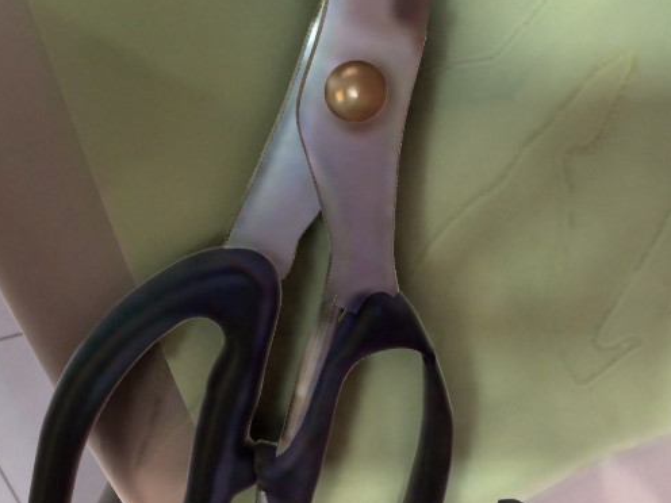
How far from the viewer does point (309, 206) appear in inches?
5.07

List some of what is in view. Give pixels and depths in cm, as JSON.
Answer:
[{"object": "dark handled scissors", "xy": [230, 287], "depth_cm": 12.9}]

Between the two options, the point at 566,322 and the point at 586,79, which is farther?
the point at 566,322

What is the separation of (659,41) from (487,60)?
0.093 feet

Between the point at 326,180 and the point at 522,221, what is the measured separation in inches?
1.49

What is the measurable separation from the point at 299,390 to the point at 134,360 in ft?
0.095

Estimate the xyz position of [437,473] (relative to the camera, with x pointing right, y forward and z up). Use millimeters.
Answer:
(19, 151, -42)

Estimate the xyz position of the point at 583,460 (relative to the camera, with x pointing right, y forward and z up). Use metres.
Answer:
(0.052, 0.164, -0.044)

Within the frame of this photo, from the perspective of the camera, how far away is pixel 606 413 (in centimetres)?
15.9

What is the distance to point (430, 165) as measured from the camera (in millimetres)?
133

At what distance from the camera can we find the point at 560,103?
0.424ft

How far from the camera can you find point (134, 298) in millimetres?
132

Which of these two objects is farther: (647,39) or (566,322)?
(566,322)

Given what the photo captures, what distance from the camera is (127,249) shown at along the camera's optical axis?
0.447 feet

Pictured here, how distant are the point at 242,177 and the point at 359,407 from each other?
5.2 centimetres

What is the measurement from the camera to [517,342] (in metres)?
0.150

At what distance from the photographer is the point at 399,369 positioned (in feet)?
0.495
